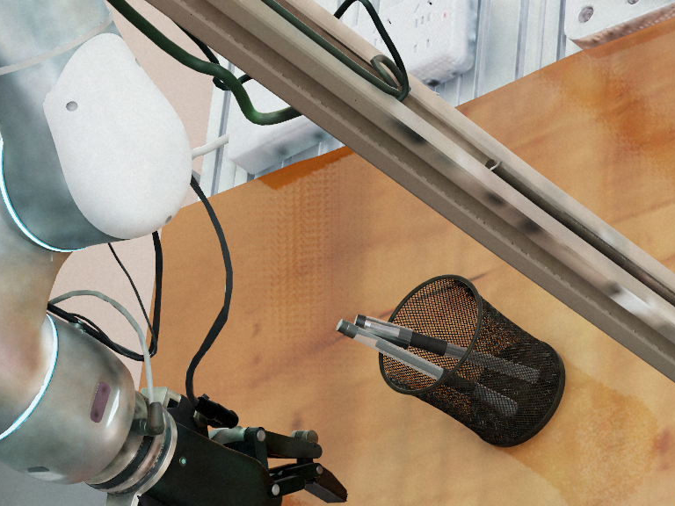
dist the spot at column 247, row 18 to the black pen holder at column 535, row 395, in metres? A rough figure will do.
1.0 meters
dist the spot at column 433, row 169 to the spot at column 649, row 134, in metres? A rough figure will do.
1.0 meters
dist the spot at column 502, row 231 to the spot at column 463, row 430, in metres? A rough figure will do.
0.9 meters
dist the spot at column 366, row 464 to the spot at column 477, row 462, in metres? A rough figure will do.
0.1 meters
Of the two, the spot at column 433, row 169 and the spot at column 649, row 134, which is closest to the camera?
the spot at column 433, row 169
How far away from the viewer does the black pen holder at column 535, row 395 sit, in metres? A rough figure will do.
2.3 meters
Given the spot at column 247, row 18 and the spot at column 366, row 464, return the one closer to the camera.
the spot at column 247, row 18
Need depth of the spot at column 477, row 462 from the camera. (Unit: metres) A rough figure will do.
2.3 meters
